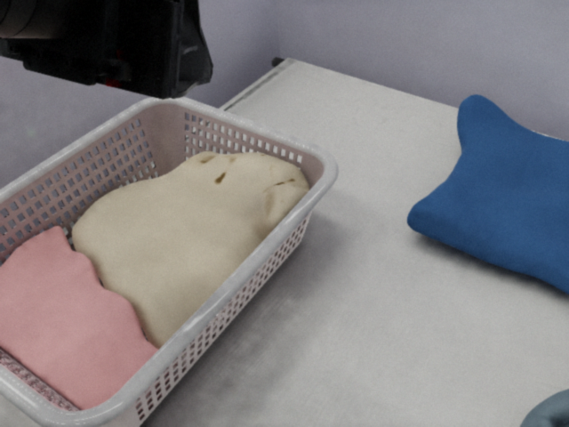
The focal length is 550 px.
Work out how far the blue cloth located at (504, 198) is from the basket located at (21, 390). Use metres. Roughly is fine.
0.49
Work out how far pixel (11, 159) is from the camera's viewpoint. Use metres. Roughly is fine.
0.61
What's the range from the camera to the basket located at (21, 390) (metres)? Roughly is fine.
0.38
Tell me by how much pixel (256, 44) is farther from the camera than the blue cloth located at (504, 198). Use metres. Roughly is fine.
0.30
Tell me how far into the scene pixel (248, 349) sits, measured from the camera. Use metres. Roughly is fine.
0.52
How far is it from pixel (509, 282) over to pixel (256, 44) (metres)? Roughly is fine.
0.55
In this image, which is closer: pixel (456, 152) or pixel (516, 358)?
pixel (516, 358)
